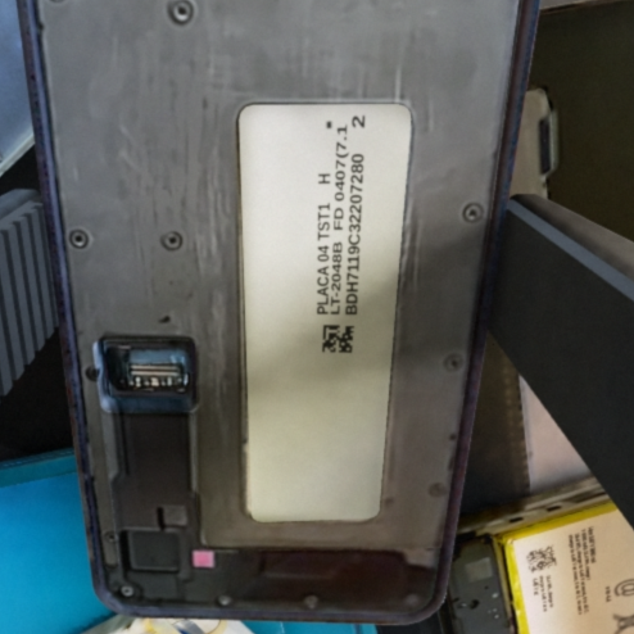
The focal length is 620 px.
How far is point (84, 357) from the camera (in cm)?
10.4
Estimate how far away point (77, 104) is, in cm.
8.9
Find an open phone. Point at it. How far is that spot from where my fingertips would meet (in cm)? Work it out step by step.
Where the fingertips would meet: pixel (272, 238), depth ≈ 11.2 cm
Open phone: pixel (220, 417), depth ≈ 10.8 cm
Forward = object depth − fingertip depth = 10.8 − 11.2 = -0.4 cm
Right of the fingertips ≈ -0.9 cm
Down from the fingertips ≈ 3.2 cm
Total distance = √(forward² + right² + down²) = √((-0.4)² + (-0.9)² + 3.2²) = 3.3 cm
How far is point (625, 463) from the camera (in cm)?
6.0
